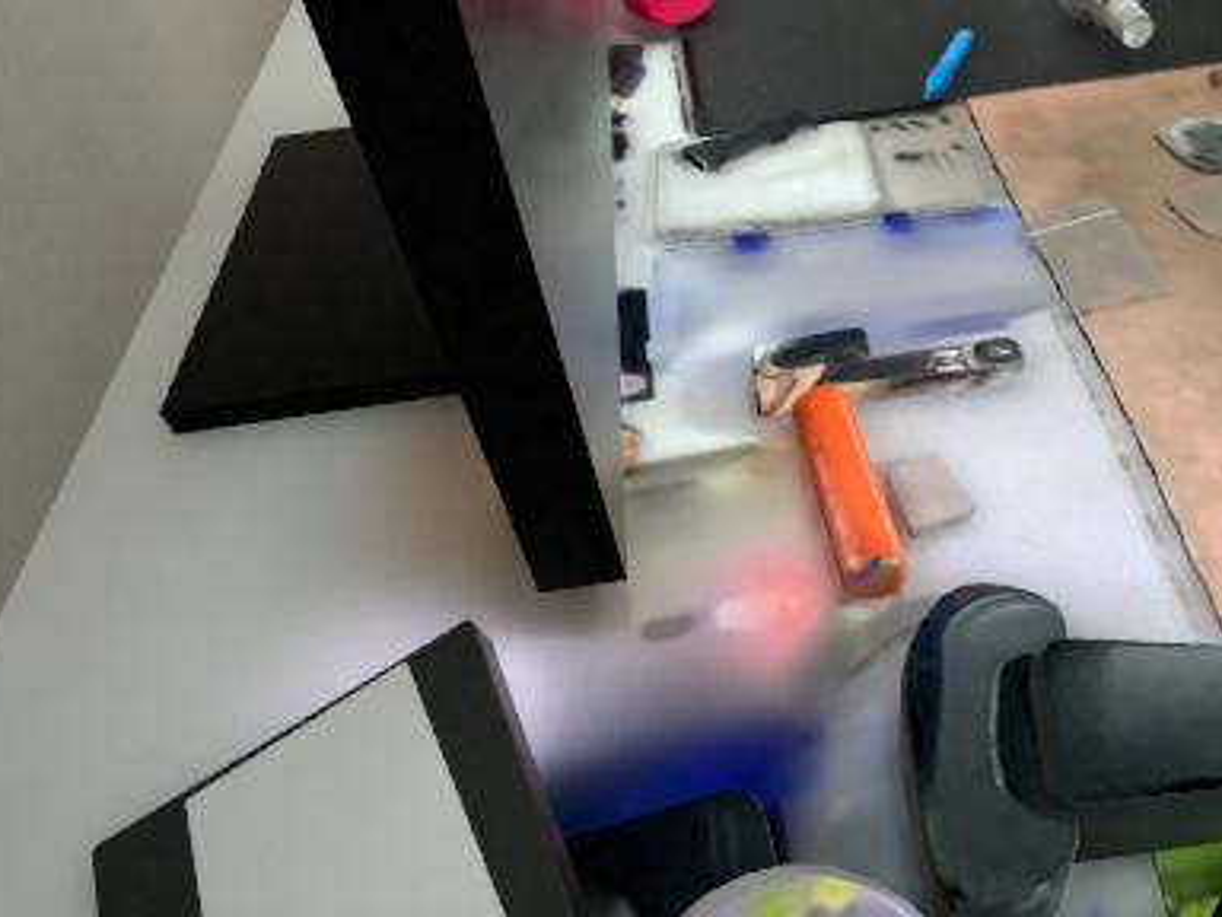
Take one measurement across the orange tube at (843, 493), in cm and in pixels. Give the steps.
True span: about 1.7 cm
Endpoints: (818, 502), (877, 482)
Span in the image = sqrt((877 - 818)^2 + (502 - 482)^2) = 62 px
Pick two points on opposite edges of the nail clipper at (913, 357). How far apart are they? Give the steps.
True span: about 8.3 cm
Endpoints: (754, 380), (1017, 343)
Span in the image = sqrt((1017 - 754)^2 + (380 - 343)^2) = 266 px
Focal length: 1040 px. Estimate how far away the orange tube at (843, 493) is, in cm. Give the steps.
Distance from the camera = focal length * true span / span in the image = 1040 * 1.7 / 62 = 28.5 cm
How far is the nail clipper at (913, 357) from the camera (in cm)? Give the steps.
Distance from the camera = focal length * true span / span in the image = 1040 * 8.3 / 266 = 32.5 cm
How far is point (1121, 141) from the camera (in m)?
0.41
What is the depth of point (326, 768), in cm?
22.7
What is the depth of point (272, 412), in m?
0.34
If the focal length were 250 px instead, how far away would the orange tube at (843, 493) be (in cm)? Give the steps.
Distance from the camera = focal length * true span / span in the image = 250 * 1.7 / 62 = 6.9 cm
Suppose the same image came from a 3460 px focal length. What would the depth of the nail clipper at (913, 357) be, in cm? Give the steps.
Distance from the camera = focal length * true span / span in the image = 3460 * 8.3 / 266 = 108.0 cm
